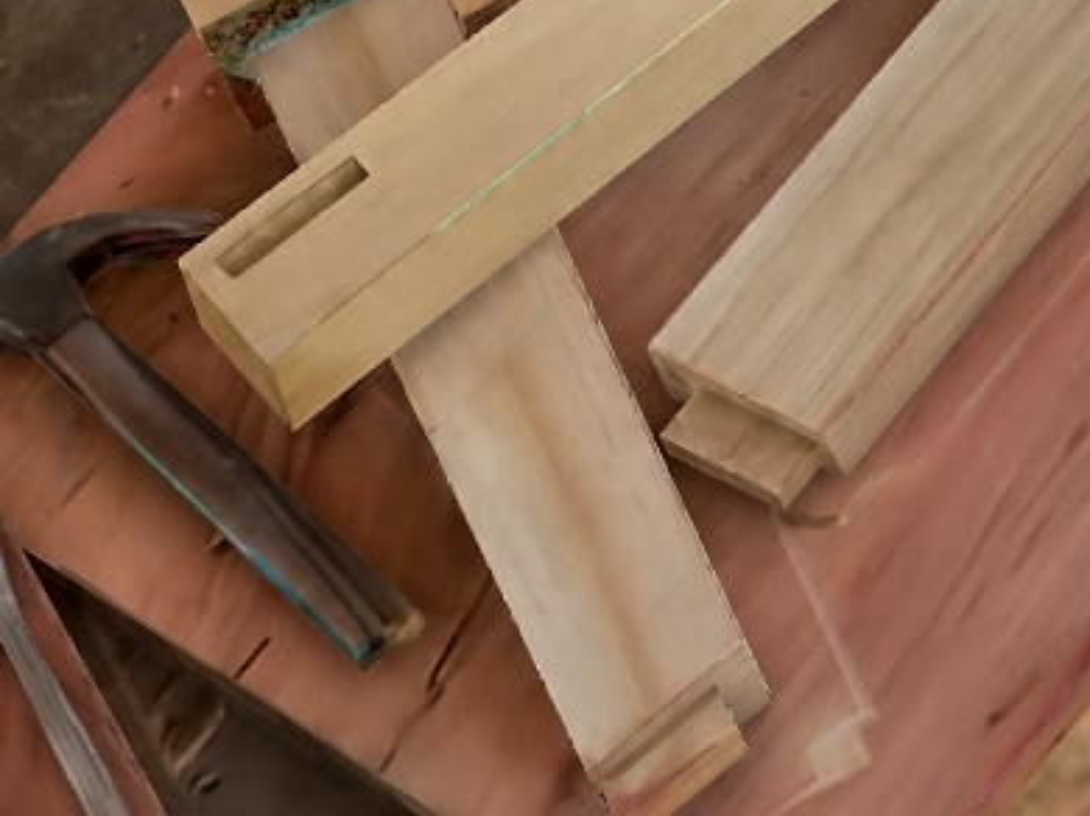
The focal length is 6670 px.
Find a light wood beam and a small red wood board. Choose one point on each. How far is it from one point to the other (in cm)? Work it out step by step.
Light wood beam: pixel (610, 674), depth ≈ 245.8 cm
Small red wood board: pixel (135, 789), depth ≈ 250.9 cm
Gap in the image plane ≈ 18.7 cm
Depth gap = 250.9 − 245.8 = 5.1 cm
Distance = √(gap in the image plane² + depth gap²) = √(18.7² + 5.1²) = 19.4 cm
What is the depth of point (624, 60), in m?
2.554
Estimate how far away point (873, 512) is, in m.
2.519
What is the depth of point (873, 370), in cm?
251.5
